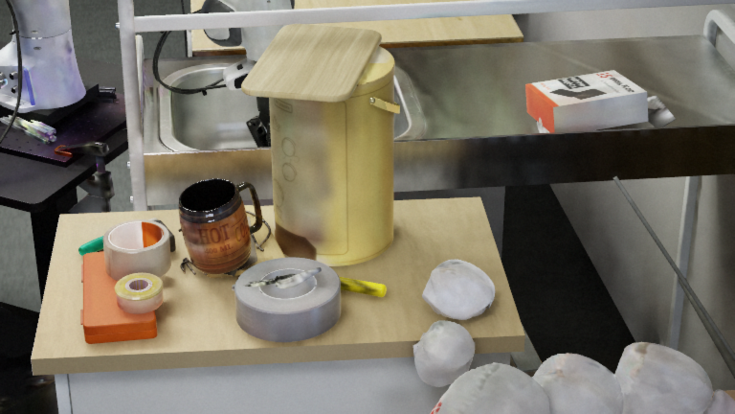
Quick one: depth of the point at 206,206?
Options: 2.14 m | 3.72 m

2.14 m

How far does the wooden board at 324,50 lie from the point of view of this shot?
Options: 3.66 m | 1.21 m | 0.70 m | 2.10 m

2.10 m

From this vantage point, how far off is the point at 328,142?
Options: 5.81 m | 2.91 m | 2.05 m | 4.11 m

2.05 m

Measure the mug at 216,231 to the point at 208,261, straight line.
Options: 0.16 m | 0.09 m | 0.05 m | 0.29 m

0.05 m

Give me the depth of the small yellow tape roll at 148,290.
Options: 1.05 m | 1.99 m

1.99 m

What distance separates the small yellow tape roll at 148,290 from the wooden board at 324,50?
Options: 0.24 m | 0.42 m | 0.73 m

0.42 m

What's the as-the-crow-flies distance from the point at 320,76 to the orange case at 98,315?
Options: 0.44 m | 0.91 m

0.44 m

